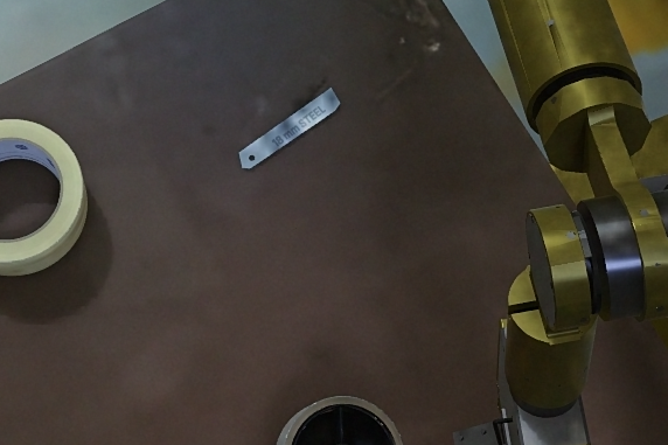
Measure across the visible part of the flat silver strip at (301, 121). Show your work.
Real size ≈ 9.3 cm
Endpoints: (241, 163), (336, 97)
Size in pixels = √((336 − 241)² + (163 − 97)²) = 116 px
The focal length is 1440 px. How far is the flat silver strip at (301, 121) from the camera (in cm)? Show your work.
Depth = focal length × real size / size in pixels = 1440 × 9.3 / 116 = 115.4 cm
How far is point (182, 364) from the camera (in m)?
1.07
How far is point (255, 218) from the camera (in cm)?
110.9
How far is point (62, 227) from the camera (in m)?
1.05
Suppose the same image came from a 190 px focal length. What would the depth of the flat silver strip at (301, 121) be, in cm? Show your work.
Depth = focal length × real size / size in pixels = 190 × 9.3 / 116 = 15.2 cm
